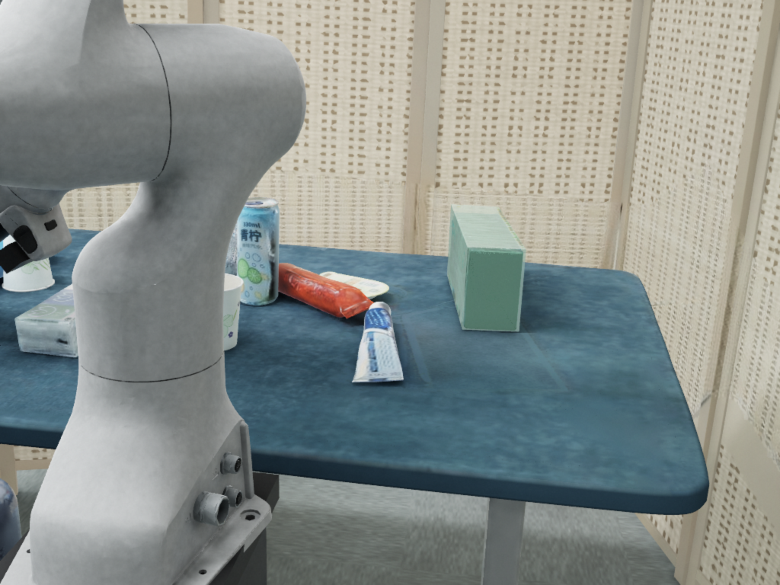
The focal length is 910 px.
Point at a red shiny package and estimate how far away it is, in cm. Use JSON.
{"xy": [317, 287], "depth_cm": 124.5}
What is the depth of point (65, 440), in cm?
67.1
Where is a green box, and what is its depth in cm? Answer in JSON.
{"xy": [495, 253], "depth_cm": 117.3}
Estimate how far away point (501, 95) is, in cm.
205.1
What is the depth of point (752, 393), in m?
1.680
